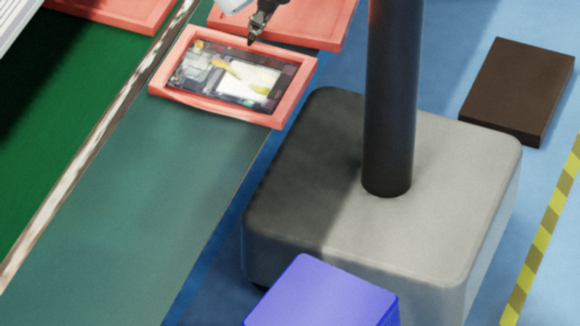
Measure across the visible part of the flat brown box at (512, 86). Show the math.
Physical size ~ 24.5 cm
Edges: (478, 72), (557, 106)
Size in pixels = sqrt((557 - 478)**2 + (106 - 72)**2) = 86 px
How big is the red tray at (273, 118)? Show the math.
Physical size ~ 33.5 cm
Edges: (165, 57), (301, 95)
Size in pixels = sqrt((301 - 165)**2 + (95 - 57)**2) = 141 px
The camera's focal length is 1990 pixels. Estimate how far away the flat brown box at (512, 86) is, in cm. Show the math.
Depth = focal length * physical size / size in pixels = 1990 * 24.5 / 86 = 566.9 cm
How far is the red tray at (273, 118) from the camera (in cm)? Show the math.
Depth = focal length * physical size / size in pixels = 1990 * 33.5 / 141 = 472.8 cm
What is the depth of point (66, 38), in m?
4.671
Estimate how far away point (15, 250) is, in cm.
418.3
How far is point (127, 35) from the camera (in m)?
4.678
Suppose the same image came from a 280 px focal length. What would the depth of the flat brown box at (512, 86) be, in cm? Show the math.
Depth = focal length * physical size / size in pixels = 280 * 24.5 / 86 = 79.8 cm
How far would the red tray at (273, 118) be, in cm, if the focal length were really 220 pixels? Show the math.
Depth = focal length * physical size / size in pixels = 220 * 33.5 / 141 = 52.3 cm
